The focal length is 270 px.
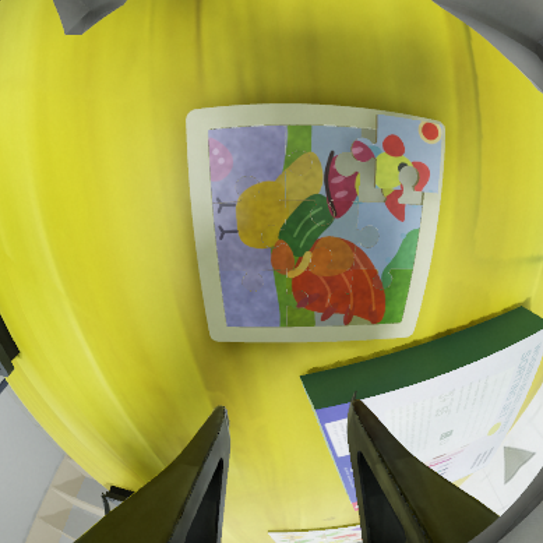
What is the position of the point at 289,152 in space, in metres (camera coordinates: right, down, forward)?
(0.007, -0.045, 0.097)

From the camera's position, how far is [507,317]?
124 mm

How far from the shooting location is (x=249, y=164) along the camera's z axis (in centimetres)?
10.0

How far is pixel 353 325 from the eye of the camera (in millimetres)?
128

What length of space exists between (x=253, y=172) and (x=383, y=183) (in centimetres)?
5.1

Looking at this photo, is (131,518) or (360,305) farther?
(360,305)

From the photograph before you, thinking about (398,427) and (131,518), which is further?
(398,427)

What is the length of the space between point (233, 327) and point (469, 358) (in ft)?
0.418

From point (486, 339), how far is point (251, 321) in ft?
0.439

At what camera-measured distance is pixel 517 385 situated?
12.1 centimetres

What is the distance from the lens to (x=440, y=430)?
0.136 m

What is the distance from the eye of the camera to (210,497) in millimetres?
68

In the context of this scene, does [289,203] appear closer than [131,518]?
No

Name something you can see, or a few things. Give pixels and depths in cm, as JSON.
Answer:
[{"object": "white framed puzzle board", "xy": [196, 169], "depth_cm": 10.1}]

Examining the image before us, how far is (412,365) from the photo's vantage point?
0.127m

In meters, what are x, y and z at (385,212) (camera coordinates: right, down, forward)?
(0.048, -0.025, 0.105)

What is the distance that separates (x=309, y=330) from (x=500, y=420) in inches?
7.37

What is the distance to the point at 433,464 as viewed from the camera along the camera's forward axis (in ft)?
0.523
